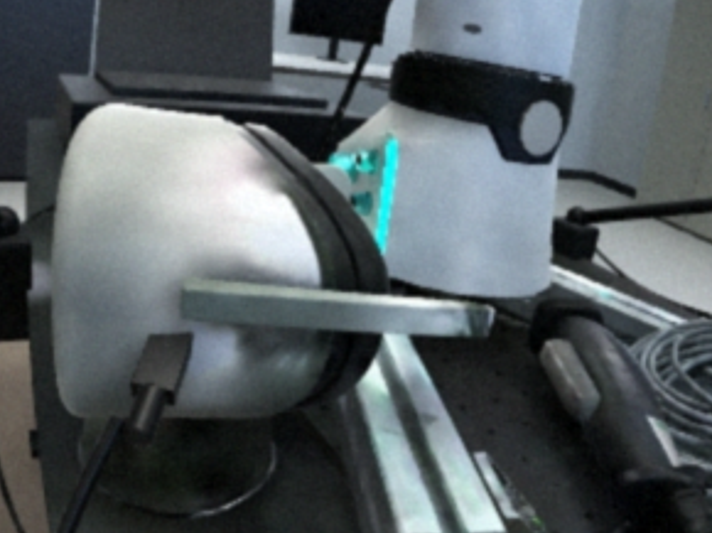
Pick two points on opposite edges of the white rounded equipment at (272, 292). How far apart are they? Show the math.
Physical span ≈ 9.0 cm
Edges: (272, 133), (272, 414)
Span in the image = 414 - 133 = 281 px
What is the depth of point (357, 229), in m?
0.177
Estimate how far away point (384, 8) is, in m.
0.462
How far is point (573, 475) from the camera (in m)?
0.287
